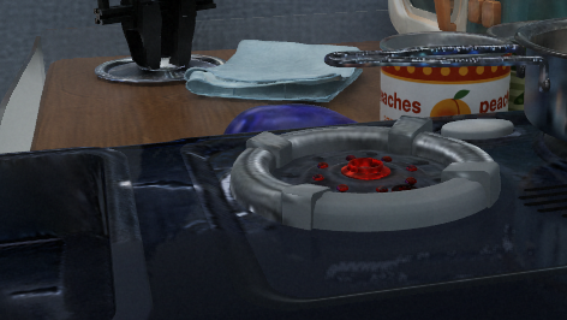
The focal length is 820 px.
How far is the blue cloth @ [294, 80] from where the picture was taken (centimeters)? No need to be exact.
53 cm

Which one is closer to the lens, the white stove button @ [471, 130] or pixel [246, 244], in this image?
pixel [246, 244]

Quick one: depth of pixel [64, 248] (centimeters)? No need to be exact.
29 cm

